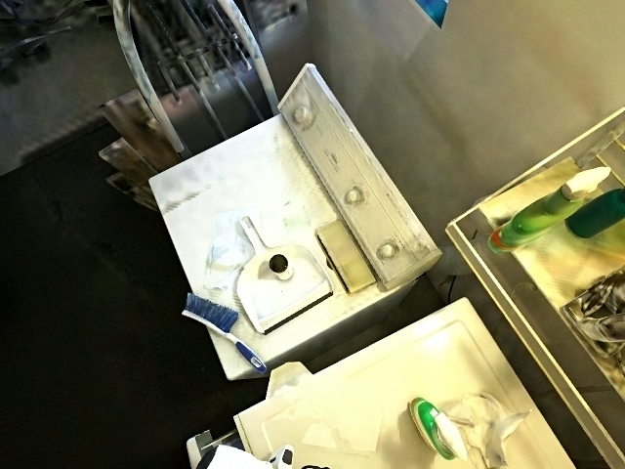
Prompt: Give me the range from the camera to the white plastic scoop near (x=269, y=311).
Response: 109.3 centimeters

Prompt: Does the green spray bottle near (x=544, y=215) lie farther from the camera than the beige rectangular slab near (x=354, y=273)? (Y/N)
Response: N

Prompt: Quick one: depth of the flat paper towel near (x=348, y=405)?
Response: 91.4 centimeters

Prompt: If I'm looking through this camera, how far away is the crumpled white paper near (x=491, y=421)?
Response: 85.4 centimeters

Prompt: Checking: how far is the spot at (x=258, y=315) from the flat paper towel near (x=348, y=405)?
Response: 35.1 centimeters

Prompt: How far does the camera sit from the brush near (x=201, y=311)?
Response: 107.9 centimeters

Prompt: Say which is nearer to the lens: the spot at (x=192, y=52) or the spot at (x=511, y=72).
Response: The spot at (x=511, y=72)

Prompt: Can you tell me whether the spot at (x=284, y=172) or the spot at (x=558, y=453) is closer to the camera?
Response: The spot at (x=558, y=453)

